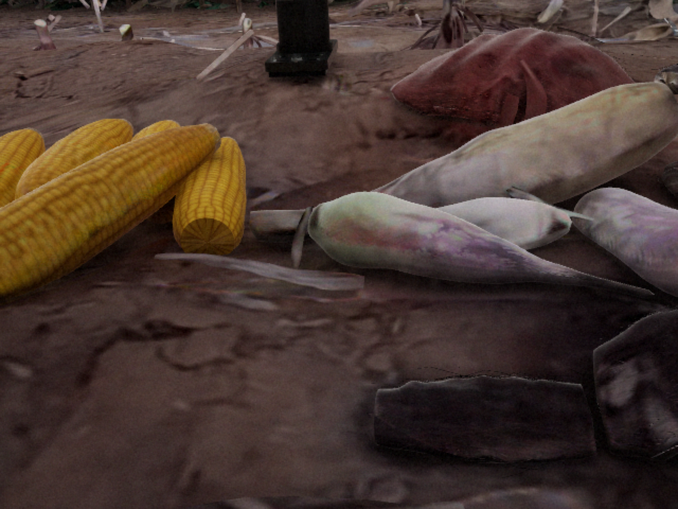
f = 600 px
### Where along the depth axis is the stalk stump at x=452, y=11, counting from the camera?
Approximately 32 in

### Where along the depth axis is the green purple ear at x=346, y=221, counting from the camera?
Approximately 13 in

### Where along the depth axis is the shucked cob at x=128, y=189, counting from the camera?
Approximately 15 in

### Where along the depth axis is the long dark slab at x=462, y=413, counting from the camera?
Approximately 9 in

